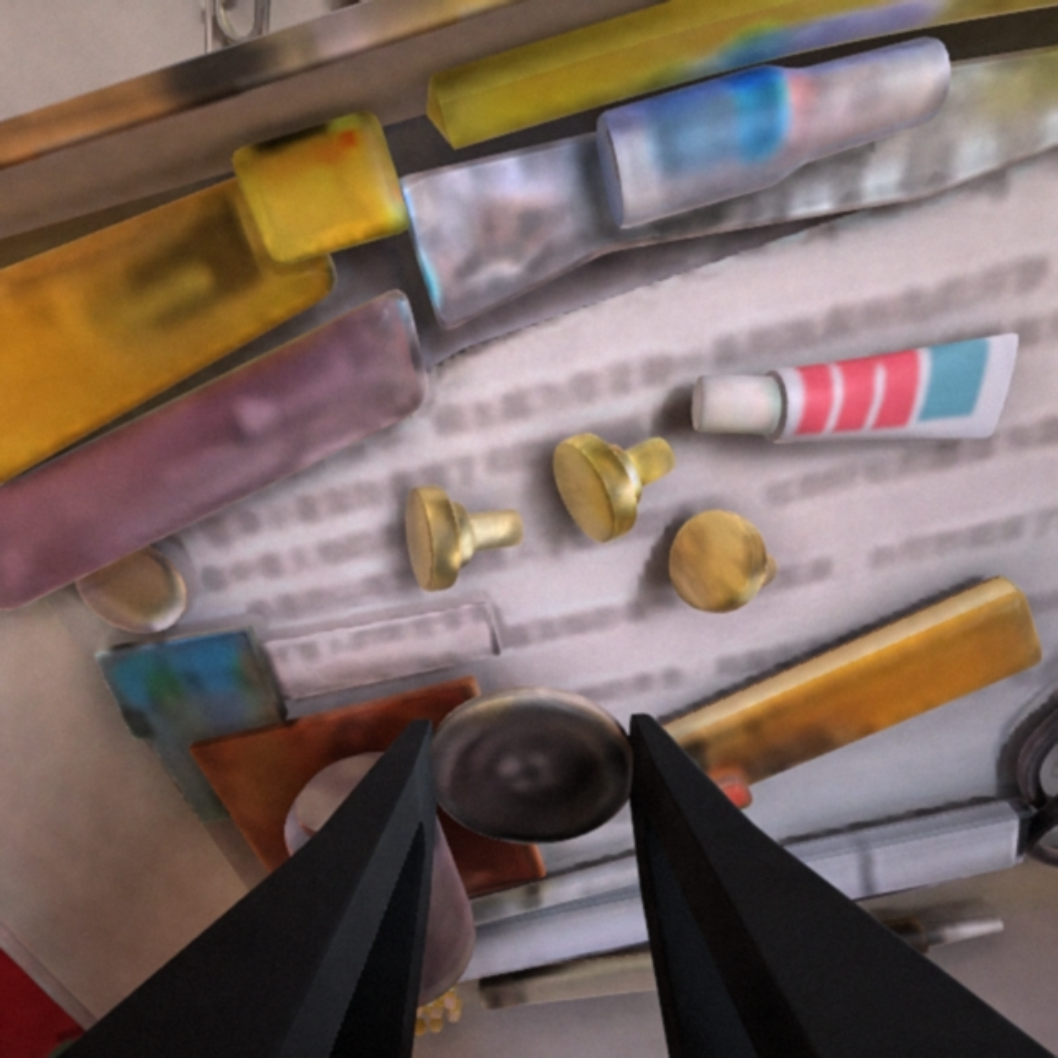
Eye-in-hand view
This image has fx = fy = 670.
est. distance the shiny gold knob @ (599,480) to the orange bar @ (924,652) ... 7.4 cm.
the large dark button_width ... 3.1 cm.
